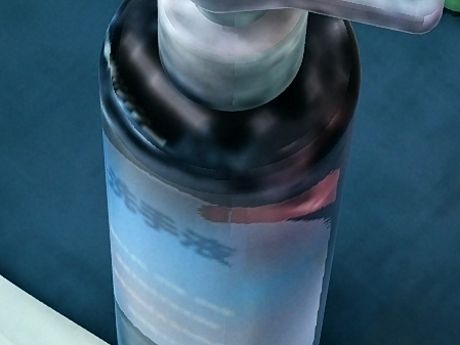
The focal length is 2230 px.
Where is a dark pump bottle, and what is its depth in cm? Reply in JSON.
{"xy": [209, 181], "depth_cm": 38.1}
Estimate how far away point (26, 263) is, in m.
0.514
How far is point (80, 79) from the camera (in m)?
0.529
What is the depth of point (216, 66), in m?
0.363
